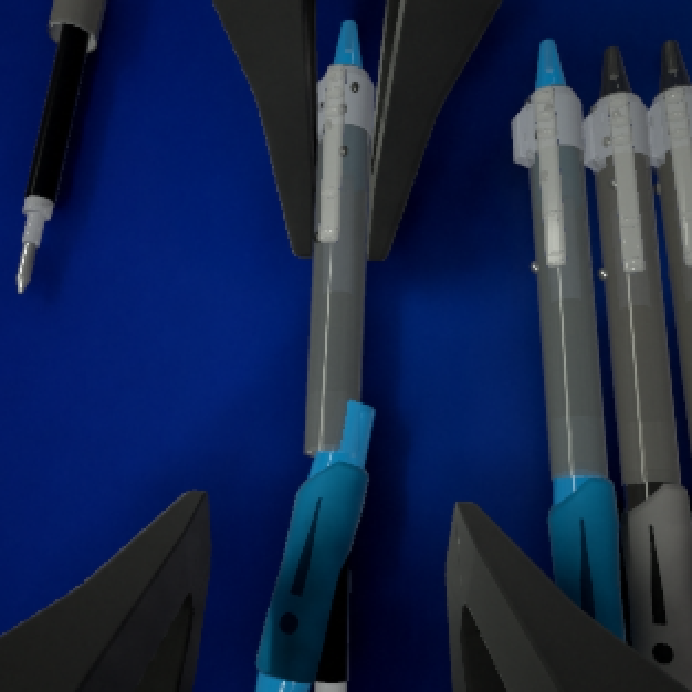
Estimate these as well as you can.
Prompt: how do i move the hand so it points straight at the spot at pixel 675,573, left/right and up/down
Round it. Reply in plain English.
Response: 6 cm to the right and 2 cm down to line up with the spot at pixel 675,573.

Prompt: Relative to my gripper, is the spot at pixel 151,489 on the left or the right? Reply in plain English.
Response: Easy: left.

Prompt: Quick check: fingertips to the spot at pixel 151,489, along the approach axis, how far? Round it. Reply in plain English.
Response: About 2 cm along the axis.

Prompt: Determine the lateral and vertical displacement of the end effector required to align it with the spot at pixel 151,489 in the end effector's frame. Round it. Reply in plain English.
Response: In the end effector's frame, pointing the fingers straight at the spot at pixel 151,489 calls for a shift of 3 cm to the left and 1 cm down.

